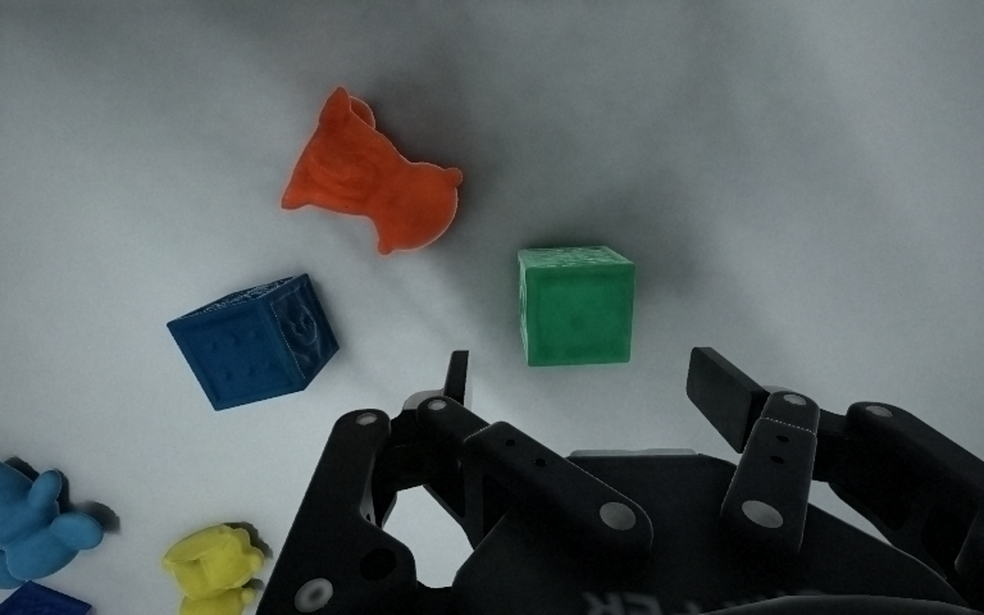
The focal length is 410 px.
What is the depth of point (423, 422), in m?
0.108
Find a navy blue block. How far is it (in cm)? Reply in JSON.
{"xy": [253, 346], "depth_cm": 21.3}
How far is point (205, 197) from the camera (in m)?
0.240
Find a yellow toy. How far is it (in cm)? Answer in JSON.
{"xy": [203, 579], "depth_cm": 29.7}
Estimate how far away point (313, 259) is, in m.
0.251
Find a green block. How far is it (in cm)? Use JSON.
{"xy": [600, 285], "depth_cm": 20.2}
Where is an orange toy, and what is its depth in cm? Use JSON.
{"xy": [341, 164], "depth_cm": 19.6}
